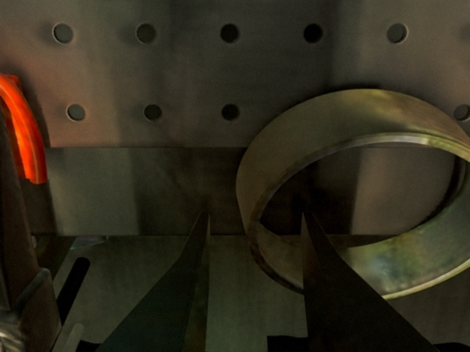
Question: Advance the TCP 0.84 inches along its approach direction: would it remain short of point [248, 6]?
Answer: Nope.

Question: Distance between end-effector fingertips and point [40, 212]? Tell me briefly.
Answer: That's about 3.5 inches.

Question: What is the lateral distance, with direction, from the gripper tips to point [314, 27]? Tell me briefly.
Answer: My estimate is 0.7 inches right.

Question: Aligning with point [248, 6]. Lateral correction? Vertical correction? Tell me briefly.
Answer: Roughly 0.1 inches left and 2.8 inches up.

